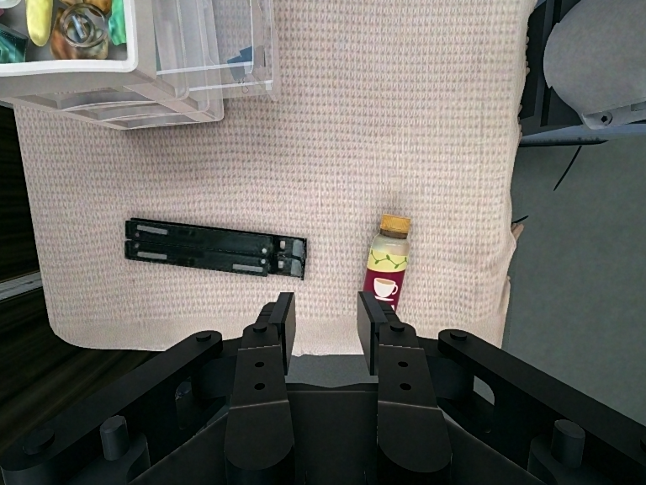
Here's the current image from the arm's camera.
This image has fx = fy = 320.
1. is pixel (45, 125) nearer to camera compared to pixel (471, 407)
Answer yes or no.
No.
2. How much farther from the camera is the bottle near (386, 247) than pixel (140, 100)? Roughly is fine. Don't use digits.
Five inches.
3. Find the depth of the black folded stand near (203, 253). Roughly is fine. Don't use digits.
Eighteen inches.
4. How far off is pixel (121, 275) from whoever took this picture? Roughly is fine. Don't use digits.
Nineteen inches.
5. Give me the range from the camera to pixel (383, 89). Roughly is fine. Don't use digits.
Seventeen inches.
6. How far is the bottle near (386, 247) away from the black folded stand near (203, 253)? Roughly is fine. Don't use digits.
Ten inches.
